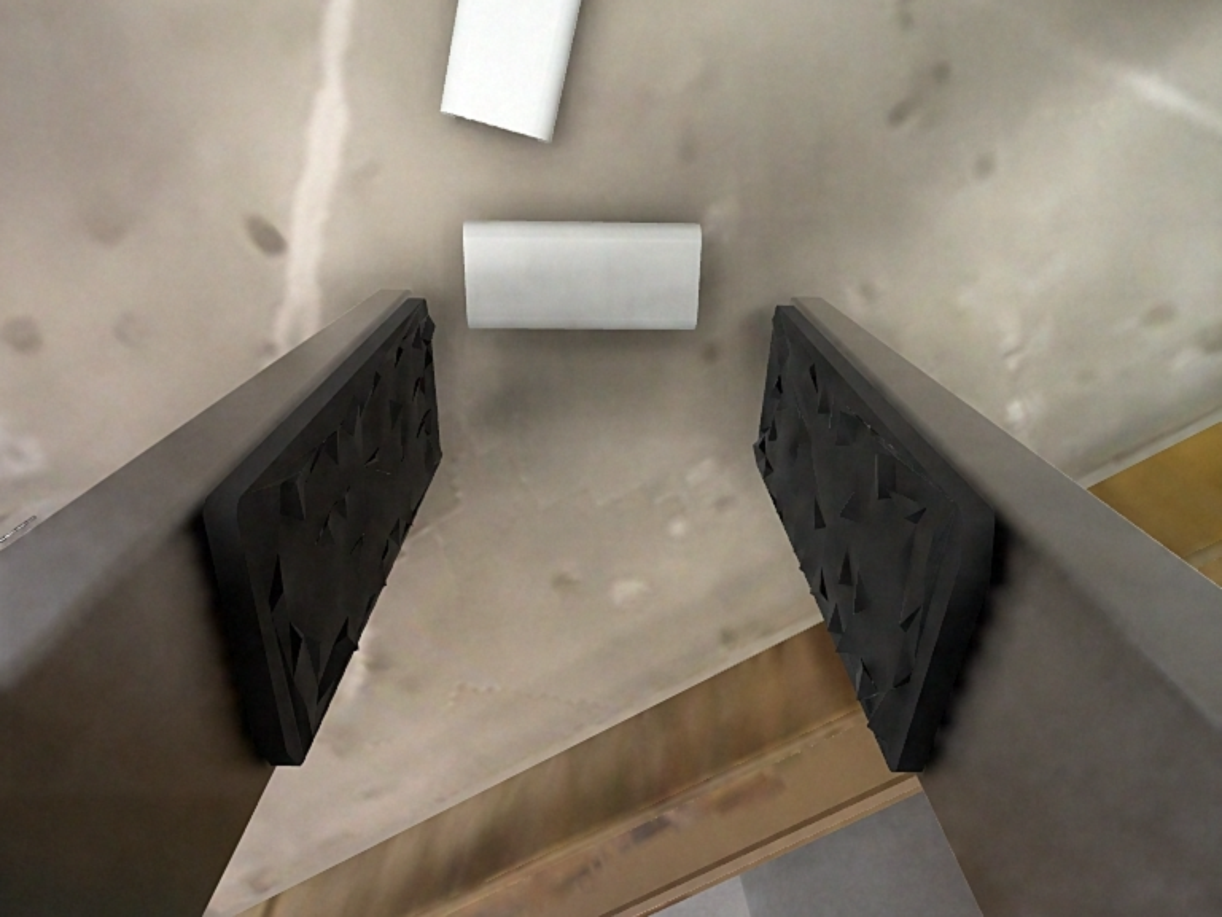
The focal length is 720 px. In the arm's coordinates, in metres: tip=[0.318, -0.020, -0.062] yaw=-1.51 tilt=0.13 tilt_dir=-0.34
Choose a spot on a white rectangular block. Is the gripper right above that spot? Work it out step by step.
White rectangular block: at (575, 266)
Going straight down, the gripper lands at: (595, 363)
Error right in the image: about -0.003 m
Error up in the image: about 0.014 m
Image right, in the arm's axes = (cos(yaw), sin(yaw)) = (cos(-1.51), sin(-1.51)) = (0.061, -0.998)
Image up, in the arm's axes = (-sin(yaw), cos(yaw)) = (0.998, 0.061)
Move = error right * image right + error up * image up = -0.003 * (0.061, -0.998) + 0.014 * (0.998, 0.061) = (0.014, 0.004) m
Goal = tip + move = (0.318, -0.020) + (0.014, 0.004) = (0.332, -0.016) m
Length of the move = sqrt(0.014^2 + 0.004^2) = 0.015 m
Lined up (within 0.02 m)? 0.015 < 0.02, so yes
